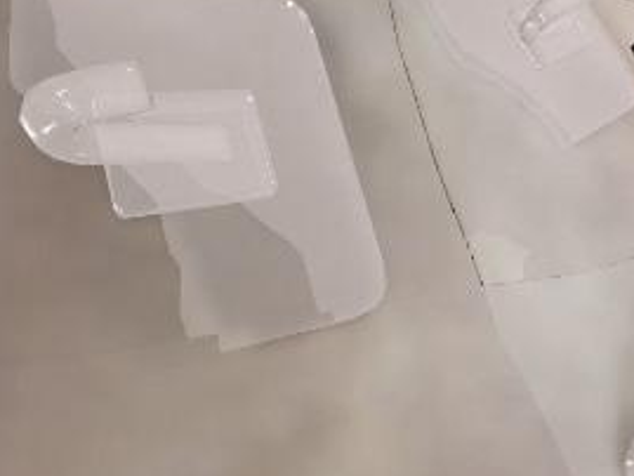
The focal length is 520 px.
**If you measured straight from point (621, 24) to point (121, 349) with a ruler, what would you get?
A. 40 centimetres
B. 187 centimetres
C. 19 centimetres
D. 87 centimetres**
C.

**What is the Euclidean distance between point (602, 368) and point (119, 380)?
A. 5 centimetres
B. 17 centimetres
C. 9 centimetres**
C.

**What's the straight distance from point (17, 222) over to point (510, 397)?
A. 8 centimetres
B. 5 centimetres**
A.

**Out of point (602, 368) and point (17, 222), which is closer in?
A. point (602, 368)
B. point (17, 222)**
B.

**In terms of depth, which comes first from the camera: point (121, 349) or point (621, 24)?
A. point (121, 349)
B. point (621, 24)**
A.

**Please report how much more distance separates the camera from point (517, 366) than from point (119, 380). (in cm) A rough figure will do.**
2 centimetres

**What distance separates point (510, 397) from the camera?
A. 9 centimetres
B. 15 centimetres**
A.

